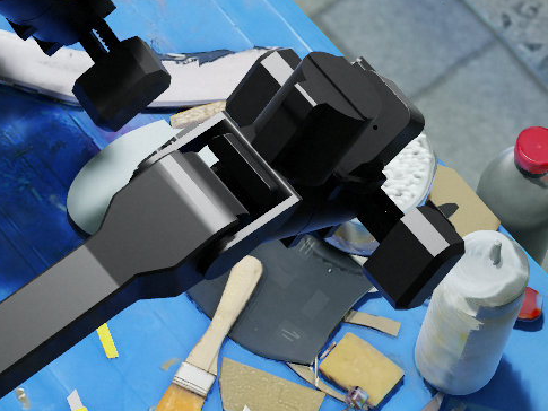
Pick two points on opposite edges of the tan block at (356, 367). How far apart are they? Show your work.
Real span: about 5.4 cm
Endpoints: (333, 349), (389, 393)
Span in pixels = sqrt((389 - 333)^2 + (393 - 349)^2) = 71 px
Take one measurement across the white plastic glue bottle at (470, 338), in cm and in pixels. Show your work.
Real span: about 6.3 cm
Endpoints: (422, 322), (503, 350)
Span in pixels = sqrt((503 - 422)^2 + (350 - 322)^2) = 86 px
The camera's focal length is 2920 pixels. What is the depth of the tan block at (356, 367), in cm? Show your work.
Depth = focal length * real span / span in pixels = 2920 * 5.4 / 71 = 222.1 cm
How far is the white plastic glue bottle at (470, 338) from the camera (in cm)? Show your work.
Depth = focal length * real span / span in pixels = 2920 * 6.3 / 86 = 213.9 cm
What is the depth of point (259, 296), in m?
2.219
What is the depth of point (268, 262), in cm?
223.4
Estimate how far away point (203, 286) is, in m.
2.220
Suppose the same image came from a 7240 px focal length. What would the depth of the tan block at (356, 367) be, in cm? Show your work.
Depth = focal length * real span / span in pixels = 7240 * 5.4 / 71 = 550.6 cm
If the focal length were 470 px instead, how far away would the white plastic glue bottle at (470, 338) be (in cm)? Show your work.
Depth = focal length * real span / span in pixels = 470 * 6.3 / 86 = 34.4 cm
